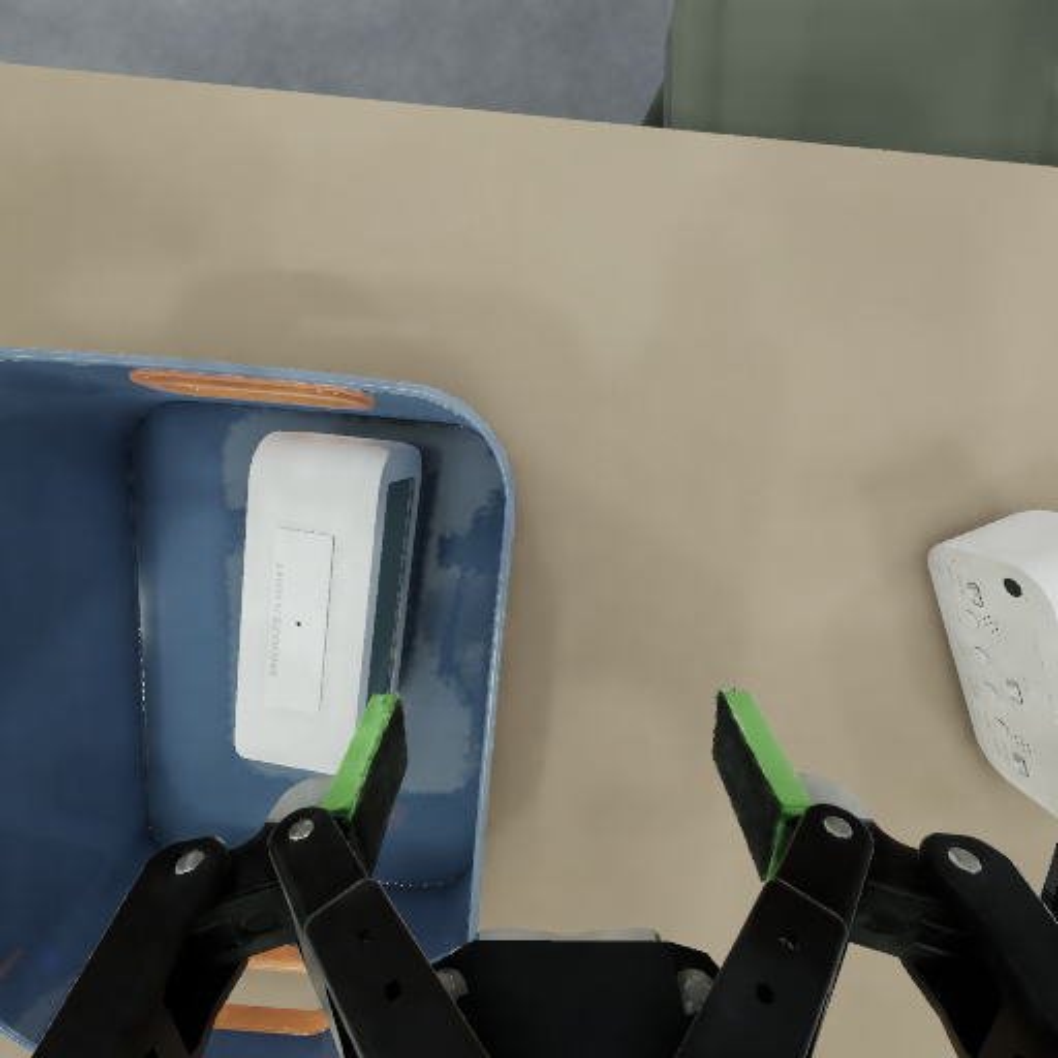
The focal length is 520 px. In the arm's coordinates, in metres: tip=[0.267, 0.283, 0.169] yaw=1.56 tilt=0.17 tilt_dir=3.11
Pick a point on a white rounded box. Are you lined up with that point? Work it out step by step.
White rounded box: at (310, 604)
Spot straight below the gripper: (548, 585)
Offset right in the image ≈ -0.088 m
Offset up in the image ≈ 0.019 m (measured in the arm's xy plane; from this camera angle, the point appears below the landing spot)
Image right, in the arm's axes = (cos(yaw), sin(yaw)) = (cos(1.56), sin(1.56)) = (0.011, 1.000)
Image up, in the arm's axes = (-sin(yaw), cos(yaw)) = (-1.000, 0.011)
Move = offset right × image right + offset up × image up = -0.088 × (0.011, 1.000) + 0.019 × (-1.000, 0.011) = (-0.020, -0.088) m
Target = tip + move = (0.267, 0.283) + (-0.020, -0.088) = (0.247, 0.195) m
Distance to move = √((-0.020)² + (-0.088)²) = 0.090 m
Lined up (within 0.02 m)? 0.090 ≥ 0.02, so no
